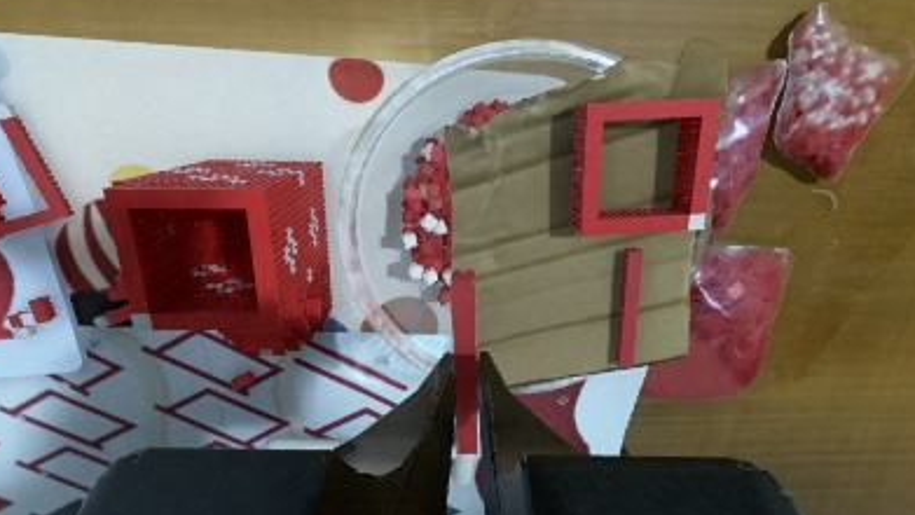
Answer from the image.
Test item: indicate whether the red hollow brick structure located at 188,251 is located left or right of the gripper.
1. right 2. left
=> 2
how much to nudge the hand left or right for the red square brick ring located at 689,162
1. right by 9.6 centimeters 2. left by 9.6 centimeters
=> 1
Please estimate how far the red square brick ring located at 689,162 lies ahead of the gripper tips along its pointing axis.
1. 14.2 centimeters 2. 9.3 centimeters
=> 2
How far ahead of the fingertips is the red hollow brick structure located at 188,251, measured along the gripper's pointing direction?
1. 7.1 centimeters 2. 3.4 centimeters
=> 1
